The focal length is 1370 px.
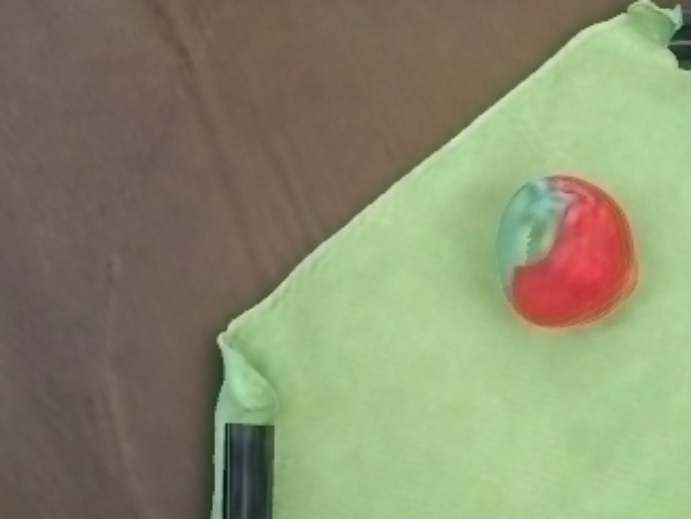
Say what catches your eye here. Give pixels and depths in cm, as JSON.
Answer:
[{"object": "red strawberry", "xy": [553, 286], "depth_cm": 39.3}]

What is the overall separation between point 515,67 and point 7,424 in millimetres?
192

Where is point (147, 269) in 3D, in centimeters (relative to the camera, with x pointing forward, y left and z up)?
(41.4, 6.0, -0.3)

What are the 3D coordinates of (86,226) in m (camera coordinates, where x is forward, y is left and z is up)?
(0.413, 0.079, 0.010)

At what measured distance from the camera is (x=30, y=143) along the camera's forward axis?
41.4cm

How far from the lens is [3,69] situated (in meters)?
0.42

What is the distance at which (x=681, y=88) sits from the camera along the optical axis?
0.44 metres

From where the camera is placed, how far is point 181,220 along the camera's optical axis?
417 mm

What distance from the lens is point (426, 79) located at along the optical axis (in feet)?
1.42

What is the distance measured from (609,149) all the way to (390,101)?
69 millimetres

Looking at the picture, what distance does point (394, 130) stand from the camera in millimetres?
430

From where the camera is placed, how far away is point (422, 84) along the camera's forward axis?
433 millimetres

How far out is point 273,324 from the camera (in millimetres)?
412
